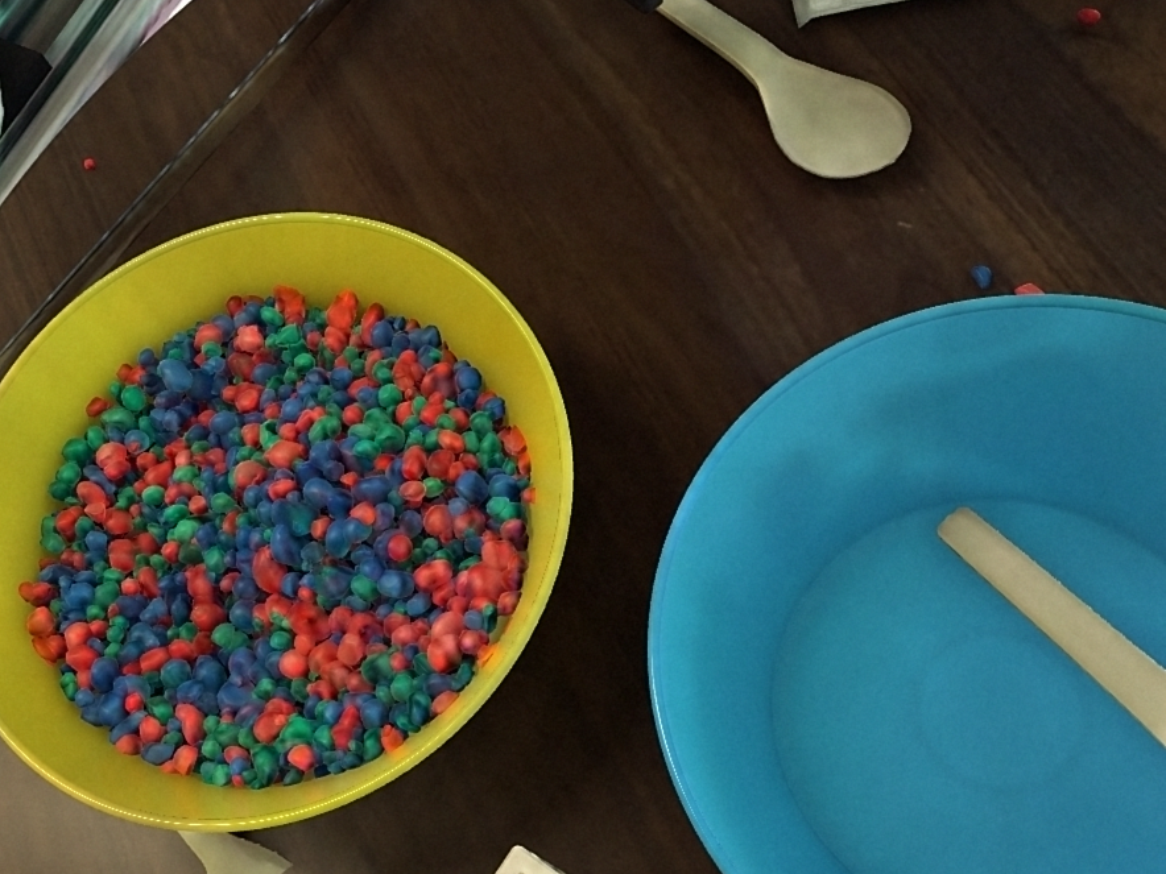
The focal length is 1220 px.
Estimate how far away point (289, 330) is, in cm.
35.9
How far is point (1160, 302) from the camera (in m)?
0.356
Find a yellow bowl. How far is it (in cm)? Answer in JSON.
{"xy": [95, 347], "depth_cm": 36.2}
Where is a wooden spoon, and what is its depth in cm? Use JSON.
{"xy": [860, 120], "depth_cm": 39.2}
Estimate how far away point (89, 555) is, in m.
0.355
